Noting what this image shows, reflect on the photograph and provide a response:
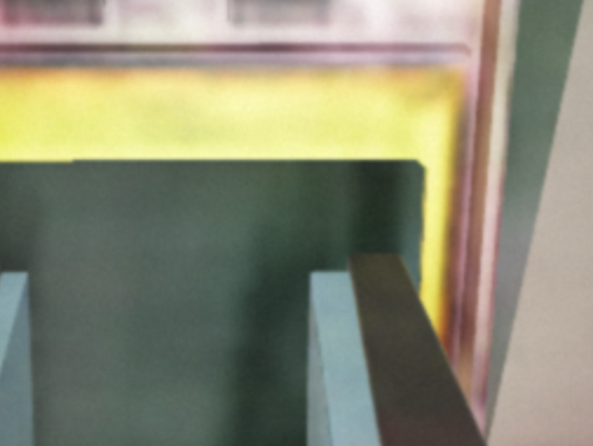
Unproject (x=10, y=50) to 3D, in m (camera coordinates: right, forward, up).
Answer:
(-0.020, 0.126, 0.012)

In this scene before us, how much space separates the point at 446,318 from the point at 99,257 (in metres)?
0.050

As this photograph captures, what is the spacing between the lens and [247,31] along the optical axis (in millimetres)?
127

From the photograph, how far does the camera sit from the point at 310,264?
18.0 cm

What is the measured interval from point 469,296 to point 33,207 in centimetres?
5.6

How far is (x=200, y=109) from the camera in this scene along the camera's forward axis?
0.426ft

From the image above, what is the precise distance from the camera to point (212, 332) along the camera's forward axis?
0.603 feet

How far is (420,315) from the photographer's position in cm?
12.8

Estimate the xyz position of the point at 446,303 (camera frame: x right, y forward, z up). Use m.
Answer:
(0.012, 0.139, -0.006)

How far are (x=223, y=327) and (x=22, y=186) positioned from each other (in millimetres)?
26

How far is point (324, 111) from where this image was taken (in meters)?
0.130

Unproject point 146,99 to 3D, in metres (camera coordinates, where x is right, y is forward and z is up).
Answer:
(-0.011, 0.129, 0.009)

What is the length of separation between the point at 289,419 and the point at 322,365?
6.8cm

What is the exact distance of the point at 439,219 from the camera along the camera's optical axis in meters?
0.135

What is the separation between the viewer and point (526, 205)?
177mm

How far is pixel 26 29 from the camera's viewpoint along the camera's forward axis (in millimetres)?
126

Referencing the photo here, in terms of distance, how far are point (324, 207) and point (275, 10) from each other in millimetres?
53
